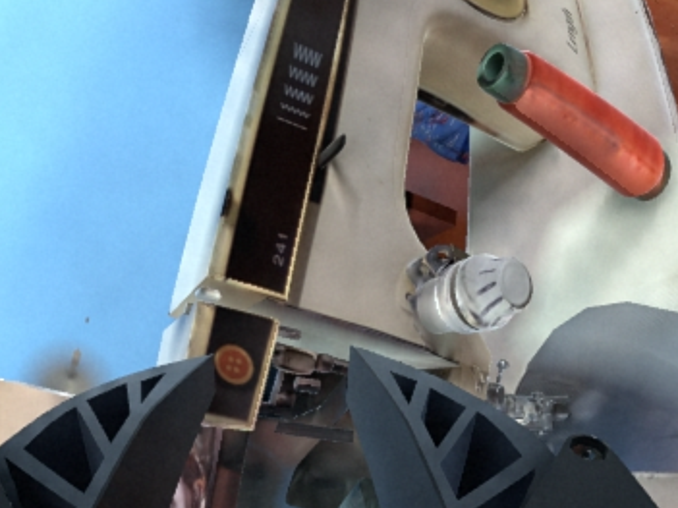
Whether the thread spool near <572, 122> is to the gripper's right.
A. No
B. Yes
B
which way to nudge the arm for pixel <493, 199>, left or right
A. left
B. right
B
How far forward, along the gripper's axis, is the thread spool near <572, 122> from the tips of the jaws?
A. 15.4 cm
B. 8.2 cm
B
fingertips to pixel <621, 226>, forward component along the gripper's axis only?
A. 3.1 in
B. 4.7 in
B
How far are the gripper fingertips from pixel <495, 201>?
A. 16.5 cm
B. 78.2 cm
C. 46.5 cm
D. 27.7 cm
D
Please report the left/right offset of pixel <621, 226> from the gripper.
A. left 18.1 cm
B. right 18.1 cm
B
